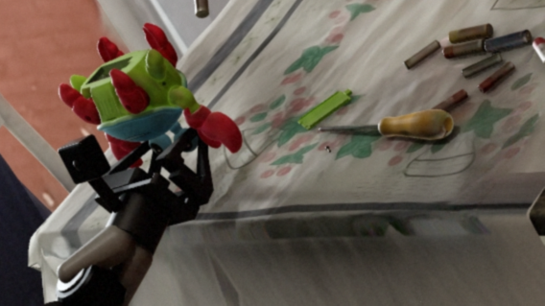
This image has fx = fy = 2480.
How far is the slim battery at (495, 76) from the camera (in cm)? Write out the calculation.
Actual size ≈ 4.4 cm
Edges: (479, 90), (513, 63)
Apparent size = √((513 − 479)² + (90 − 63)²) = 43 px
Distance from the camera = focal length × actual size / apparent size = 2480 × 4.4 / 43 = 253.8 cm
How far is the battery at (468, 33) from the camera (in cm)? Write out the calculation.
Actual size ≈ 5.1 cm
Edges: (448, 38), (493, 29)
Apparent size = √((493 − 448)² + (38 − 29)²) = 46 px
Distance from the camera = focal length × actual size / apparent size = 2480 × 5.1 / 46 = 275.0 cm
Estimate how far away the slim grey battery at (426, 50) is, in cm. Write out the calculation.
Actual size ≈ 4.5 cm
Edges: (405, 66), (439, 42)
Apparent size = √((439 − 405)² + (66 − 42)²) = 42 px
Distance from the camera = focal length × actual size / apparent size = 2480 × 4.5 / 42 = 265.7 cm
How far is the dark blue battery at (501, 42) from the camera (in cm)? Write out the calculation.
Actual size ≈ 5.2 cm
Edges: (484, 47), (531, 35)
Apparent size = √((531 − 484)² + (47 − 35)²) = 49 px
Distance from the camera = focal length × actual size / apparent size = 2480 × 5.2 / 49 = 263.2 cm
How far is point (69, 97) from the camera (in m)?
2.559
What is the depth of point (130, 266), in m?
2.507
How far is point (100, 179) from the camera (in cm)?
250.8
